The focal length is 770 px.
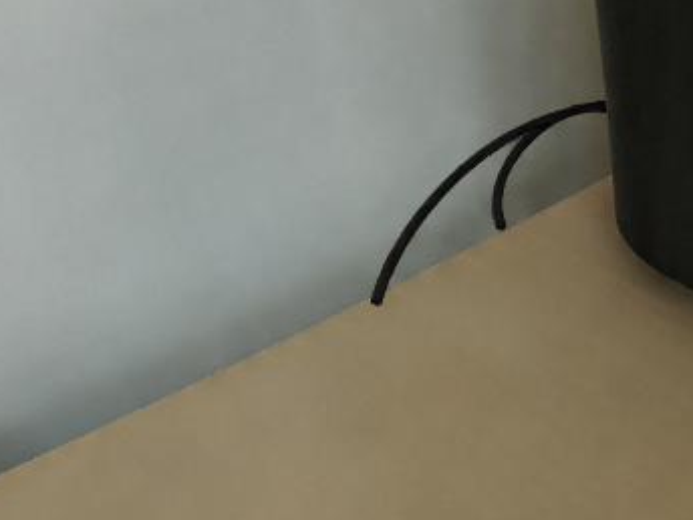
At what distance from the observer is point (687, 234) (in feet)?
0.569

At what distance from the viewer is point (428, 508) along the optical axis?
0.151 metres

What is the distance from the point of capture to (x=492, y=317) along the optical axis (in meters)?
0.200

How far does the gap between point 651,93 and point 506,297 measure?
0.069m

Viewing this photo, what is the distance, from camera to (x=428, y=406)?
17.7 cm

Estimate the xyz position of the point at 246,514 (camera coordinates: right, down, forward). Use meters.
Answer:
(-0.022, 0.055, 0.161)

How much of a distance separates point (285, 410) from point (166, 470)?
1.30 inches

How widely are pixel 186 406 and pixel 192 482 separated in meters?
0.029

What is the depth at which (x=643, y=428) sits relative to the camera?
0.500ft

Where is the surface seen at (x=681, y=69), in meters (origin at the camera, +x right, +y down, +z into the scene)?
(0.073, -0.041, 0.152)

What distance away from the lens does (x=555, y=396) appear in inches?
6.64

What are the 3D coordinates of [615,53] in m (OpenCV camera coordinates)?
(0.065, -0.050, 0.174)

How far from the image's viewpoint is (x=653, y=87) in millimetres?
162

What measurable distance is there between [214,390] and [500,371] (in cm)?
7.5

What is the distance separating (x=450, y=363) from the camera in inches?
7.41

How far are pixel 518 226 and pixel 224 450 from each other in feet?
0.377

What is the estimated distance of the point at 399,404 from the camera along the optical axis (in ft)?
0.591

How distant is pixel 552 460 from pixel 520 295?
62 millimetres
